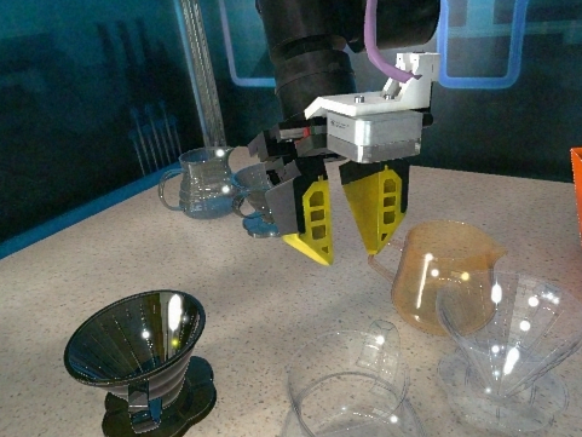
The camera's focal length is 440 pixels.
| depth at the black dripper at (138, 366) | 38.8 cm |
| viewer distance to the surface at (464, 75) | 71.7 cm |
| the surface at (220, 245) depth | 63.0 cm |
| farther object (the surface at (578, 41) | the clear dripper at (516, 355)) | the surface at (578, 41) |
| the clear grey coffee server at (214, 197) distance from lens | 68.6 cm |
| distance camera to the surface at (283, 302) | 49.5 cm |
